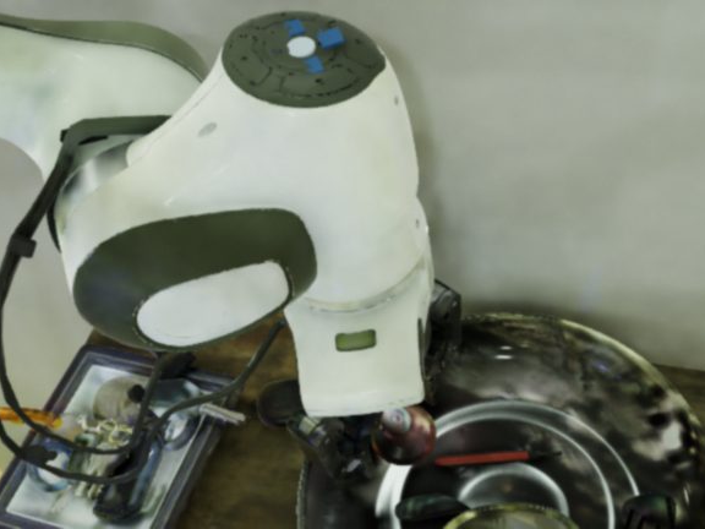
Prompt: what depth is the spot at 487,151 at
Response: about 25.2 inches

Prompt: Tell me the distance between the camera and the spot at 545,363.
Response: about 29.0 inches

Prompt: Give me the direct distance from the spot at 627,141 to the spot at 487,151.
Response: about 3.5 inches

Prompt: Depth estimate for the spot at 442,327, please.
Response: about 26.6 inches

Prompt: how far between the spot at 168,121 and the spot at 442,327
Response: about 11.3 inches

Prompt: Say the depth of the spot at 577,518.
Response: about 26.6 inches

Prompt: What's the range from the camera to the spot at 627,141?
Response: about 23.8 inches

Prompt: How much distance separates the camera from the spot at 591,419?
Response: about 28.2 inches

